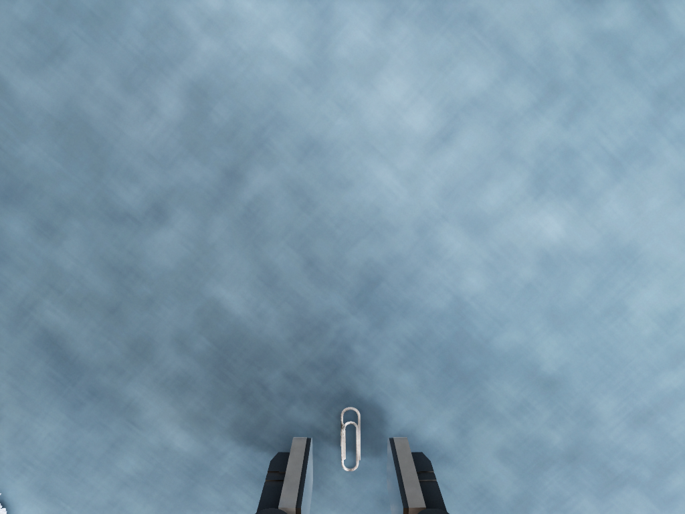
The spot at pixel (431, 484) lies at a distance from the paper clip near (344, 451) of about 45 millimeters.
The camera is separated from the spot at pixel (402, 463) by 151 millimeters.
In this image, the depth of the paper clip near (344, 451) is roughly 181 millimeters.
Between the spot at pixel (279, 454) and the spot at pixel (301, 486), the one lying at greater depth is the spot at pixel (279, 454).
